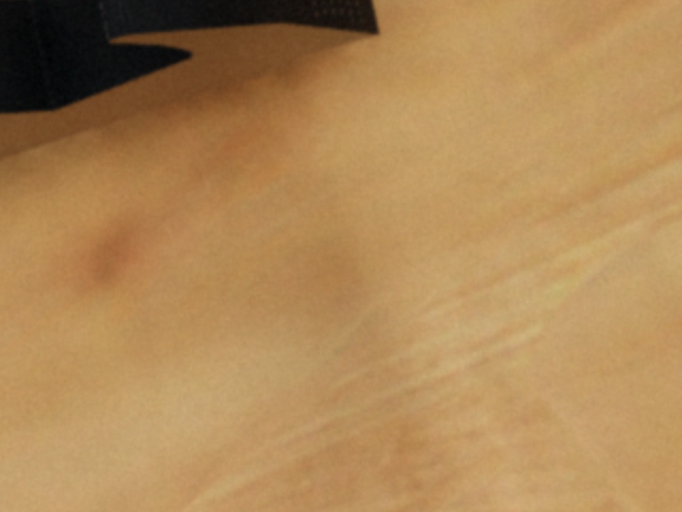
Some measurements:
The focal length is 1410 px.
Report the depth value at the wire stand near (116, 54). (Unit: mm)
163 mm.

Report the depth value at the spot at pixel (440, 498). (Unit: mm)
180 mm.

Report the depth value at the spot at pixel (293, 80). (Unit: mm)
187 mm.

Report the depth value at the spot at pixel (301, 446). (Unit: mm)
183 mm.

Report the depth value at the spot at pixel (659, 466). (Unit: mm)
175 mm.

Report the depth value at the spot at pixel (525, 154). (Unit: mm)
181 mm.

